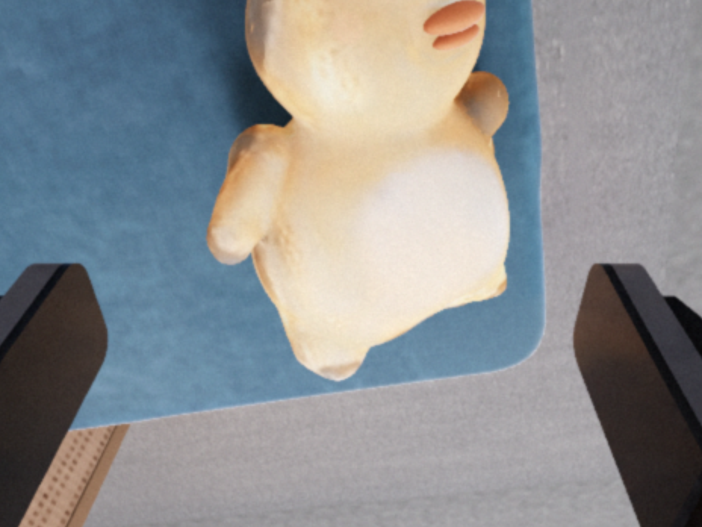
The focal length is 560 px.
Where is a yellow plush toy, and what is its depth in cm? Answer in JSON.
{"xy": [375, 82], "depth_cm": 19.0}
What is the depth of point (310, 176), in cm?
22.4
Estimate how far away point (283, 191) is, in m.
0.230
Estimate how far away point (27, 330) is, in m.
0.080
